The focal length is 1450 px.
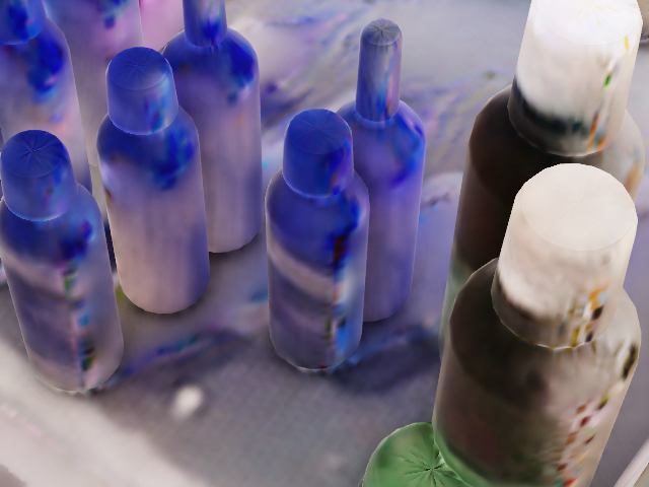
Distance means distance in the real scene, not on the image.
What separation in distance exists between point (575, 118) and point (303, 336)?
0.336ft

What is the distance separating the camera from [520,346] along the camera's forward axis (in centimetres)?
27.7

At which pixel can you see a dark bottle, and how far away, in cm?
(555, 401), 27.8 cm

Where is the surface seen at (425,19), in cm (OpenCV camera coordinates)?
(3.1, -6.9, 44.6)

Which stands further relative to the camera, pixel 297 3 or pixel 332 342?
pixel 297 3

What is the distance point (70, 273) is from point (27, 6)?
2.52 inches

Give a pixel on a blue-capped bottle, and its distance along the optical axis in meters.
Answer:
(136, 156), 0.331 meters

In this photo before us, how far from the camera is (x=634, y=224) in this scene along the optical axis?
10.09 inches

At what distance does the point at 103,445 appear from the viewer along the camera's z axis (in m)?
0.358

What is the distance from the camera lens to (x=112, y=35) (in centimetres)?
36.5

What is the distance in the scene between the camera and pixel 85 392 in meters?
0.367

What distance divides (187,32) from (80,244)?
0.056 meters

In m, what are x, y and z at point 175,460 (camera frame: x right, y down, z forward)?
(-0.037, 0.053, 0.356)

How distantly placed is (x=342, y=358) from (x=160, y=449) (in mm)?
51

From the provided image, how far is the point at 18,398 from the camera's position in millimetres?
366

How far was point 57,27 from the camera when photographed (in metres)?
0.355

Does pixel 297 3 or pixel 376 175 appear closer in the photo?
pixel 376 175

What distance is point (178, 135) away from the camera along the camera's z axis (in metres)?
0.333

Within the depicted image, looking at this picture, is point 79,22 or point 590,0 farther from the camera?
point 79,22
